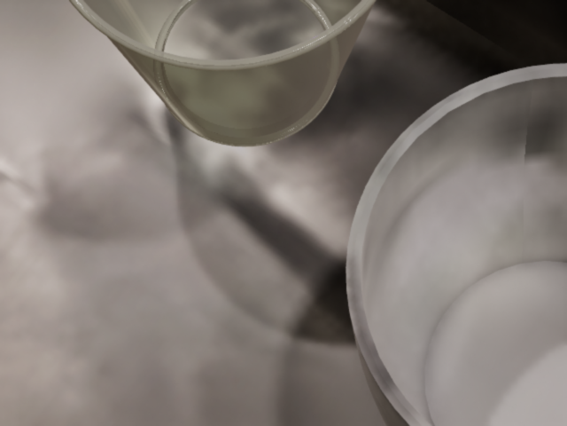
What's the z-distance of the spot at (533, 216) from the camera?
615 mm
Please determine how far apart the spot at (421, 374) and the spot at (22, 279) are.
115 mm
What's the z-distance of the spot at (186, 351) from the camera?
625 mm
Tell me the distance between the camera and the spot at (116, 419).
619 mm
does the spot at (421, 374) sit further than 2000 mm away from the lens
no
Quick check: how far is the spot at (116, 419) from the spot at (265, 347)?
45 mm
